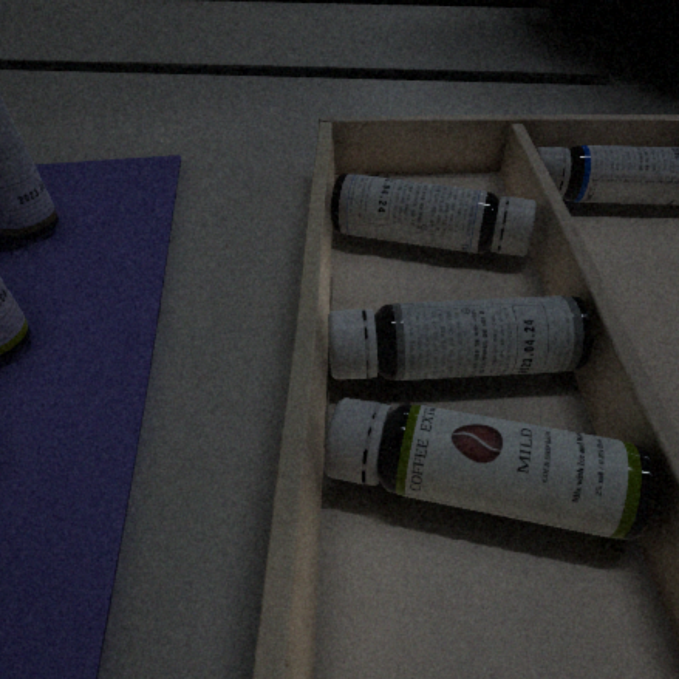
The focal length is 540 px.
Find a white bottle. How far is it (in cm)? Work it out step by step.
Position in the image: (591, 174)
Opposite edges: (643, 204), (645, 147)
Size in pixels = √((645 − 643)² + (204 − 147)²) = 57 px
Real size ≈ 2.3 cm
Distance from the camera = focal length × real size / size in pixels = 540 × 2.3 / 57 = 21.8 cm
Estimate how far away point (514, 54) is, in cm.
38.6
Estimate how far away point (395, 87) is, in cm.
34.3
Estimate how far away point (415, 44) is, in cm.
39.9
